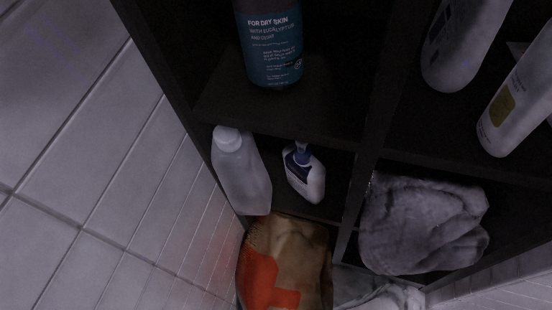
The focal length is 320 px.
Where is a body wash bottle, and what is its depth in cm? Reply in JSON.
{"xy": [267, 24], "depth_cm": 27.8}
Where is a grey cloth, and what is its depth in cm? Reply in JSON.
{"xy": [407, 200], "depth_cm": 44.6}
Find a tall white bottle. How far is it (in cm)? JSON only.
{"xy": [254, 191], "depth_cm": 45.1}
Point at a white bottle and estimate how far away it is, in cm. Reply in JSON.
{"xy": [463, 42], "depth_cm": 26.5}
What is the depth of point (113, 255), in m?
0.318
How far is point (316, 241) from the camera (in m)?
0.585
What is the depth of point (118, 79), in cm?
27.8
